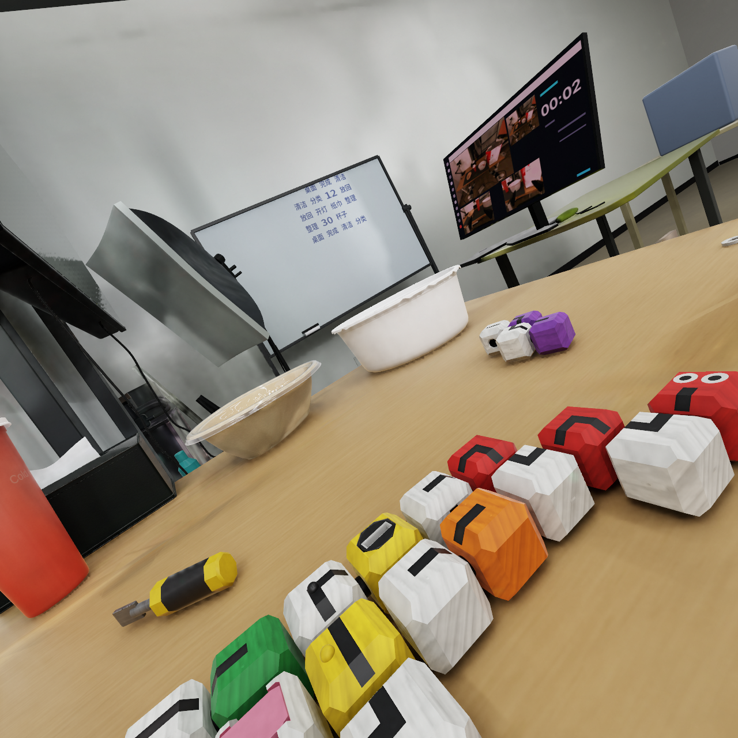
closer to viewer the black tissue box near <103, 513> vs the screwdriver: the screwdriver
width of the screwdriver in scene: 2 cm
the screwdriver longest visible dimension: 9 cm
